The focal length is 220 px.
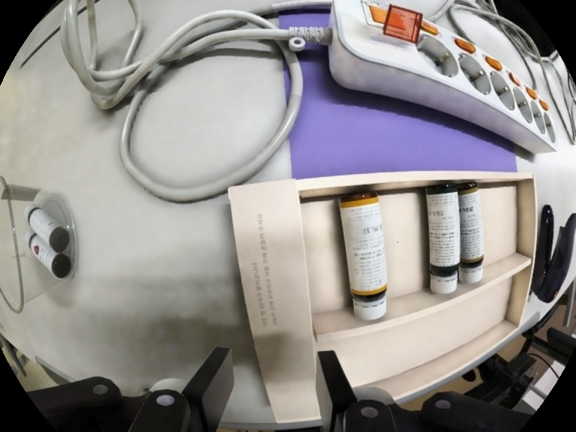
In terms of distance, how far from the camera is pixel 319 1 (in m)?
0.118

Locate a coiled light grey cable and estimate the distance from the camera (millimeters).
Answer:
(198, 193), 128 millimeters

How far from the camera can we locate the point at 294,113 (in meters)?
0.127

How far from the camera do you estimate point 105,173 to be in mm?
133

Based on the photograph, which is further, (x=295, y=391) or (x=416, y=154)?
(x=416, y=154)

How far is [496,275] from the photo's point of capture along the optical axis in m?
0.124

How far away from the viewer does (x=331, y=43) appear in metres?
0.114

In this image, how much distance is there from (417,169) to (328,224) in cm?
8.2

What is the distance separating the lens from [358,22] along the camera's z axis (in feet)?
0.307

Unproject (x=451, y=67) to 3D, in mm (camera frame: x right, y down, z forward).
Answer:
(123, -113, 104)

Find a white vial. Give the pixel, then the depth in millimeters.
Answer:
(367,251), 114 millimeters

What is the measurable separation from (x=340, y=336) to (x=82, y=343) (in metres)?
0.283

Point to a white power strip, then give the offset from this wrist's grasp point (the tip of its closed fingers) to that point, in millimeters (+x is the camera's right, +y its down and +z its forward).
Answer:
(406, 40), offset (81, -178, 15)

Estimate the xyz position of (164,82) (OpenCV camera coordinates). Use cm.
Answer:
(-9.8, -10.6, 13.1)

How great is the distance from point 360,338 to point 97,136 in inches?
10.87

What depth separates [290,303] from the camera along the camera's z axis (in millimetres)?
112

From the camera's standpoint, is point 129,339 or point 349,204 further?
point 129,339

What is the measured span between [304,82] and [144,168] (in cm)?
13.2

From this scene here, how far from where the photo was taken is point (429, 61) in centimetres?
11.4
